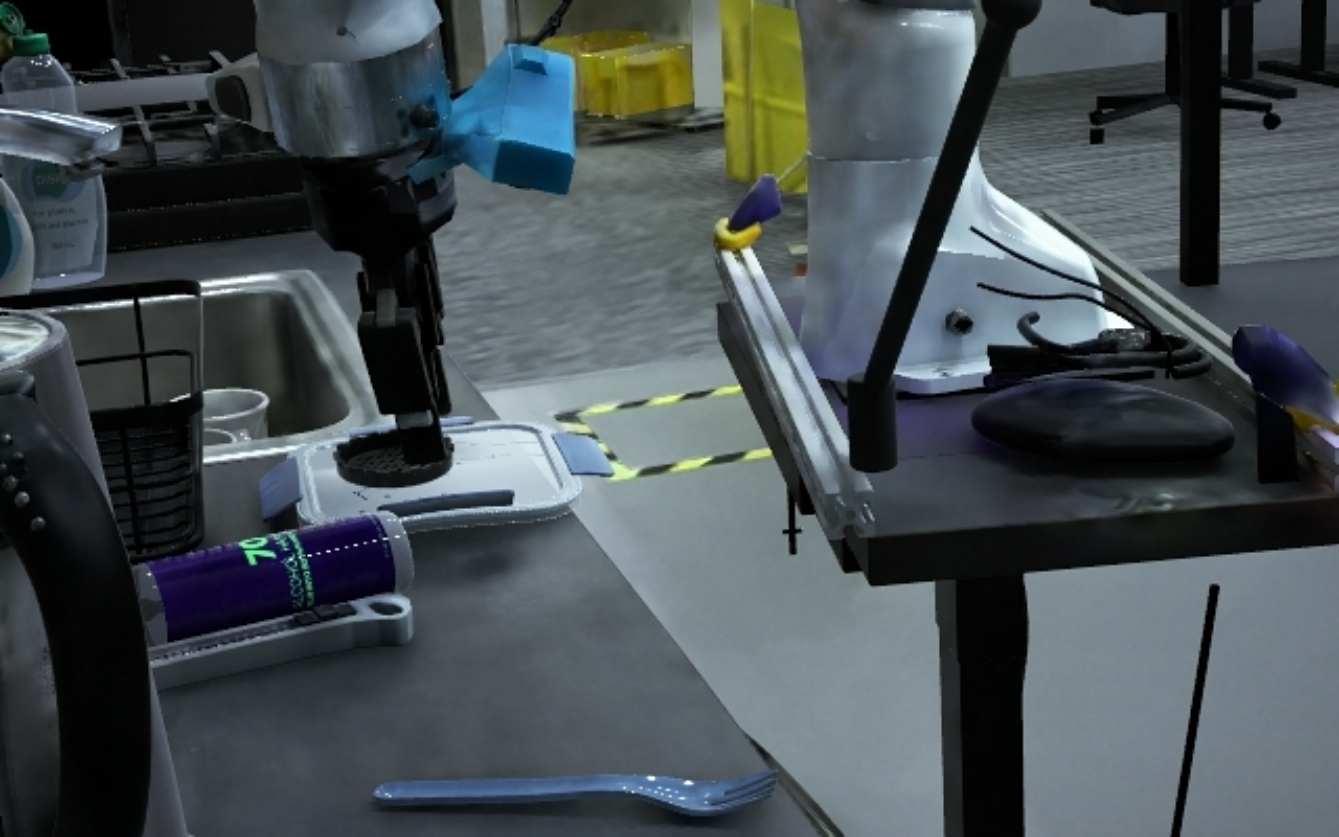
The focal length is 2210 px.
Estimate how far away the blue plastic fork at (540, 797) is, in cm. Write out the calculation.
Real size ≈ 16.8 cm
Edges: (378, 802), (771, 792)
Size in pixels = √((771 − 378)² + (802 − 792)²) = 393 px
Depth = focal length × real size ÷ size in pixels = 2210 × 16.8 ÷ 393 = 94.5 cm
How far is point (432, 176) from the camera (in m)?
1.061
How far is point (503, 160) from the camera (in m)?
1.026
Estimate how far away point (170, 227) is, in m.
2.120
